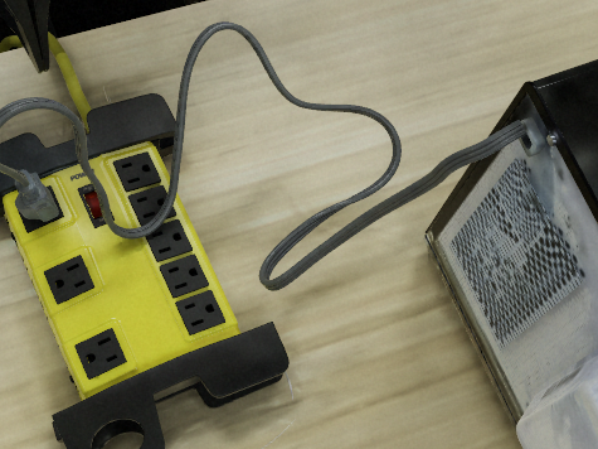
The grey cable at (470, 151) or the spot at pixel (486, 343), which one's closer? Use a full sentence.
Of the spot at pixel (486, 343) and the grey cable at (470, 151), the camera is closer to the grey cable at (470, 151).
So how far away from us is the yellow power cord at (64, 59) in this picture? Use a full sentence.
Along the camera's viewing axis, the yellow power cord at (64, 59) is 84.2 cm out.
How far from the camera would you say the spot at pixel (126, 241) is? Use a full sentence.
The image puts the spot at pixel (126, 241) at a depth of 76.2 cm.
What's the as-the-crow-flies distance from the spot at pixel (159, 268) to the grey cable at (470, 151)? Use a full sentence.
distance from the spot at pixel (159, 268) to the grey cable at (470, 151) is roughly 24.6 cm
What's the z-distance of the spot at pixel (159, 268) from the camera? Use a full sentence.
The distance between the lens and the spot at pixel (159, 268) is 75.6 cm.
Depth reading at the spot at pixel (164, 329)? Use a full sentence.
The estimated depth of the spot at pixel (164, 329) from the camera is 74.3 cm.
